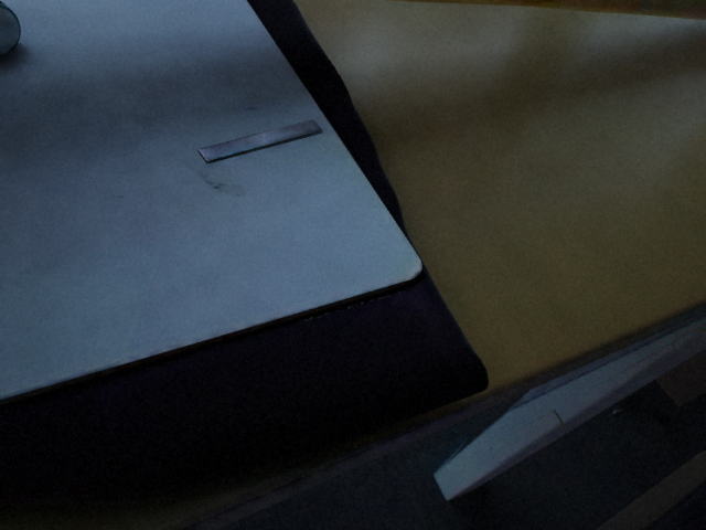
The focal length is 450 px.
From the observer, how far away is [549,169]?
282mm

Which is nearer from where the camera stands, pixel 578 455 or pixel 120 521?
pixel 120 521

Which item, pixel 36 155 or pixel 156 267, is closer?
pixel 156 267

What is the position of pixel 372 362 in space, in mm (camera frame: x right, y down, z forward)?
(6, 30, 138)

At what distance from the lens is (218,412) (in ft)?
0.407

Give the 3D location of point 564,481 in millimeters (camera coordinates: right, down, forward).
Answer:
(409, 420, 874)

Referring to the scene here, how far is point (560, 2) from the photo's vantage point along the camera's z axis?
0.338 metres

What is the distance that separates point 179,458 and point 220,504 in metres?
0.029

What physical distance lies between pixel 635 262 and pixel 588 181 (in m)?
0.064

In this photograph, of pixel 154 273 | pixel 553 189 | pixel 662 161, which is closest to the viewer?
pixel 154 273

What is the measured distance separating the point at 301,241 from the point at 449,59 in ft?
0.840

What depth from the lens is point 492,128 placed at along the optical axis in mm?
300

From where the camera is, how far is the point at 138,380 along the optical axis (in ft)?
0.422

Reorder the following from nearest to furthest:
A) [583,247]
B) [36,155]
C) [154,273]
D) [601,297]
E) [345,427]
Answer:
1. [345,427]
2. [154,273]
3. [36,155]
4. [601,297]
5. [583,247]

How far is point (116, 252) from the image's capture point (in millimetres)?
153

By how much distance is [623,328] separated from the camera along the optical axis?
211 mm

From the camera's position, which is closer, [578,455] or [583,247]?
[583,247]

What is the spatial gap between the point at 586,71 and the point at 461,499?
0.733m

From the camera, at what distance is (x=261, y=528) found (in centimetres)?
73.5

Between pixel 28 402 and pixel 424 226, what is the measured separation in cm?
17.3

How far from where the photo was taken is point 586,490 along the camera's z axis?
871 millimetres

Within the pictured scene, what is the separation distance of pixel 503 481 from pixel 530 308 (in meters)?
0.780

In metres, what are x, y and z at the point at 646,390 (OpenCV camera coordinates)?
(0.680, 0.290, 1.044)
